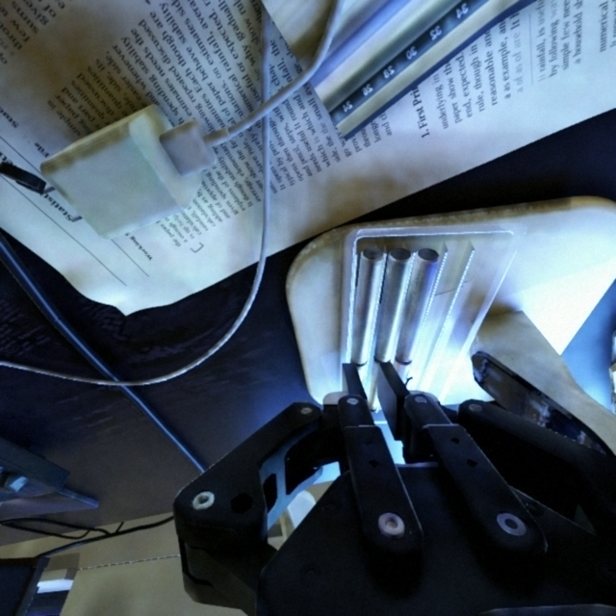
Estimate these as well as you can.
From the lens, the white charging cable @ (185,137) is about 10.5 cm away.
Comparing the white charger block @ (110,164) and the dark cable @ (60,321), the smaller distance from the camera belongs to the white charger block.
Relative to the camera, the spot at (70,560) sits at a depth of 70.2 cm.
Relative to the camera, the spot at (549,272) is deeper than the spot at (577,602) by 10.5 cm.
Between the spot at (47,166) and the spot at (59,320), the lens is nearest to the spot at (47,166).
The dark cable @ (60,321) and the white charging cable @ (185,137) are 14.6 cm apart.
